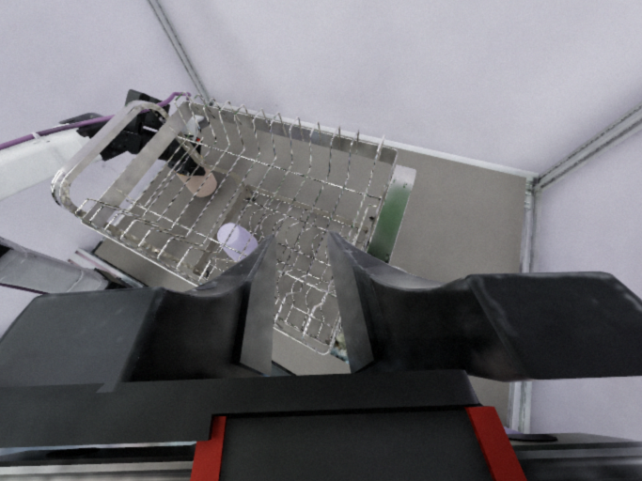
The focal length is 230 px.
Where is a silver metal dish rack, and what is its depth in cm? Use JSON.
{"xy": [384, 241], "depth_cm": 19.1}
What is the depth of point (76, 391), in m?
0.025
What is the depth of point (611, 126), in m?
0.483
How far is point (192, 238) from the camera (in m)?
0.699
